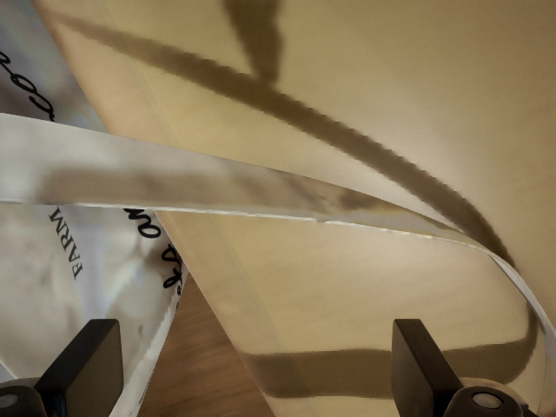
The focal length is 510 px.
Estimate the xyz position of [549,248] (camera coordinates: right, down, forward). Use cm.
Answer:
(13.1, 1.9, 24.7)

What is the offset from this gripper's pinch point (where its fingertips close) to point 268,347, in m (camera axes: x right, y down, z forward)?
(0.001, 0.037, 0.125)

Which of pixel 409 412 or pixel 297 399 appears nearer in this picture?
pixel 409 412

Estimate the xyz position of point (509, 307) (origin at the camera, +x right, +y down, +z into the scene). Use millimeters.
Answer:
(119, 51, 264)

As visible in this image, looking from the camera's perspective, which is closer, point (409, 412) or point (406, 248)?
point (409, 412)

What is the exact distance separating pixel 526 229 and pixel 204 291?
15.8cm

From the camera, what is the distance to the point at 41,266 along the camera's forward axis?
0.747ft

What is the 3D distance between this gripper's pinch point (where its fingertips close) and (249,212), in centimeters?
3.8

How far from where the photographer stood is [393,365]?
0.443 feet

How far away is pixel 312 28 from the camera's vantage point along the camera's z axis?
19.7 centimetres

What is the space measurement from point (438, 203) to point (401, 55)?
0.071 meters

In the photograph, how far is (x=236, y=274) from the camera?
0.817ft

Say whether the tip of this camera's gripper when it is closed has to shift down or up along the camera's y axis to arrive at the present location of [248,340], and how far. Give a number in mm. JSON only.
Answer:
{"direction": "down", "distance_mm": 32}

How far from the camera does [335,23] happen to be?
19.6 centimetres

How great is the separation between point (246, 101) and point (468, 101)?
0.092 m

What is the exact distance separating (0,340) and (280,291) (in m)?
0.125

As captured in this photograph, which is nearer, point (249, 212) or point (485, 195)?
point (249, 212)

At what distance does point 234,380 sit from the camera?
4.393 feet

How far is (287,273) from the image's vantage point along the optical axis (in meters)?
0.250

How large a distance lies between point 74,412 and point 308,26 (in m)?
0.154

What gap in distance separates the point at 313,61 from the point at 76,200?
108 mm

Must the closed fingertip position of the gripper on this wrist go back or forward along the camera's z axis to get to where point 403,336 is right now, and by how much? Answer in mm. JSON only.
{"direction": "back", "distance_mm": 22}

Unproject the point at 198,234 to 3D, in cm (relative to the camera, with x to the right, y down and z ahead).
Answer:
(-3.7, 1.2, 23.8)

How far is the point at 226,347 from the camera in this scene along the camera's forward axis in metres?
1.285

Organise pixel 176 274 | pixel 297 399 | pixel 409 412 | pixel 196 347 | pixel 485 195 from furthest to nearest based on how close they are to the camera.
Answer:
pixel 196 347
pixel 176 274
pixel 297 399
pixel 485 195
pixel 409 412

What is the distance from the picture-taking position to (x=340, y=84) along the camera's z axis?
0.207 m

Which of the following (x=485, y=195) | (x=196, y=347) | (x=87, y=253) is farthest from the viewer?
(x=196, y=347)
